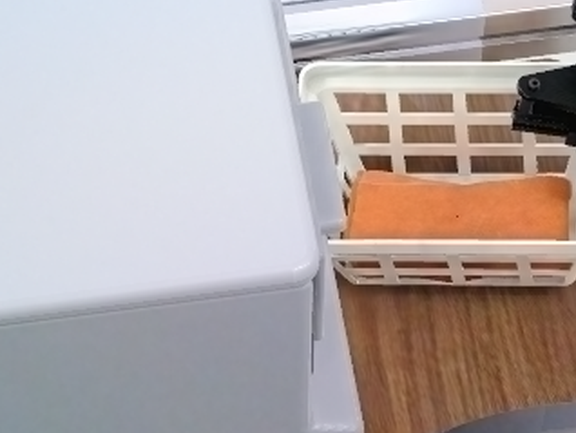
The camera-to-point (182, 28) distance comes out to 102 centimetres.
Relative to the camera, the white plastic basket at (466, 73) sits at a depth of 152 centimetres.
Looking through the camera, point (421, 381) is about 151 centimetres away.
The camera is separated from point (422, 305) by 153 centimetres.
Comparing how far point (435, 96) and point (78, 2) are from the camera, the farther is point (435, 96).
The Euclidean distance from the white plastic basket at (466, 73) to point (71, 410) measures 54 centimetres.
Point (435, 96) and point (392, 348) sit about 14 centimetres from each other.
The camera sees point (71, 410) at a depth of 102 centimetres.
